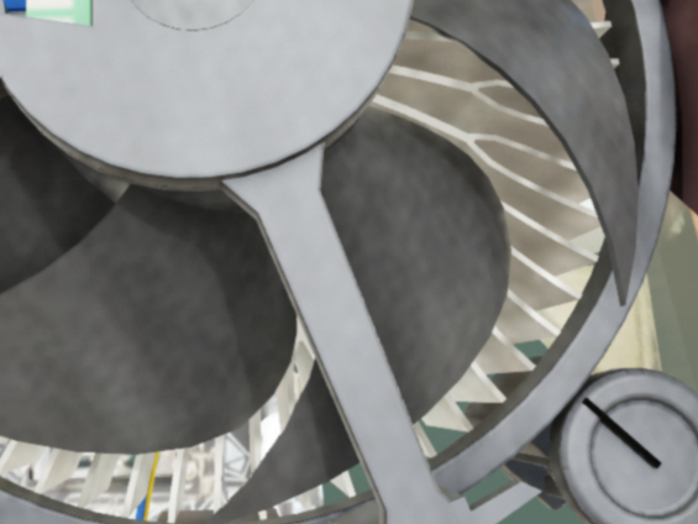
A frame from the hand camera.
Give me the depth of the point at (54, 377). approx. 66 mm
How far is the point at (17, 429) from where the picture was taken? approx. 66 mm
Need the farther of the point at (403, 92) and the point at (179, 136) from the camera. the point at (403, 92)
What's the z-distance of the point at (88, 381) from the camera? approx. 67 mm
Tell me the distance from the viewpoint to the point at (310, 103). approx. 61 mm
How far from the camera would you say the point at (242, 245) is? approx. 75 mm
